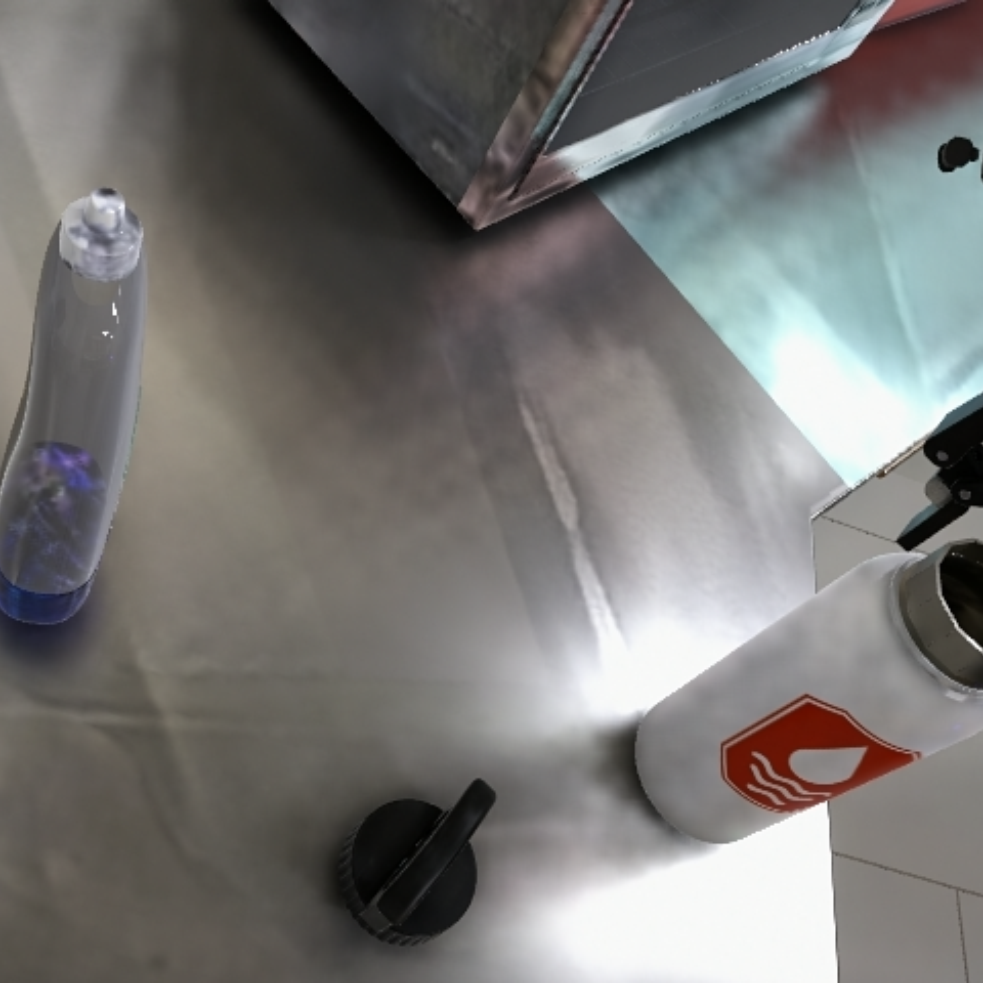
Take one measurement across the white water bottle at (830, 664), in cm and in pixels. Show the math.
Physical size ≈ 8.8 cm
Endpoints: (800, 604), (885, 774)
Apparent size = √((885 − 800)² + (774 − 604)²) = 190 px
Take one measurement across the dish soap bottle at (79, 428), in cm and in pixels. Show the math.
Physical size ≈ 5.2 cm
Endpoints: (16, 415), (132, 439)
Apparent size = √((132 − 16)² + (439 − 415)²) = 118 px
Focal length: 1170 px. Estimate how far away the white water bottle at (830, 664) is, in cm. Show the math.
Distance = focal length × physical size / apparent size = 1170 × 8.8 / 190 = 54.2 cm
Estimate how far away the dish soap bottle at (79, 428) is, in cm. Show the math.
Distance = focal length × physical size / apparent size = 1170 × 5.2 / 118 = 51.6 cm
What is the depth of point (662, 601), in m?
0.755
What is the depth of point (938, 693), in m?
0.509
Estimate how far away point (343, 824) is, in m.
0.610
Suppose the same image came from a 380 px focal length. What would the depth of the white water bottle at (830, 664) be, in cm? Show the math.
Distance = focal length × physical size / apparent size = 380 × 8.8 / 190 = 17.6 cm
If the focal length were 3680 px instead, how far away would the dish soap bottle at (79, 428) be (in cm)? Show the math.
Distance = focal length × physical size / apparent size = 3680 × 5.2 / 118 = 162.2 cm
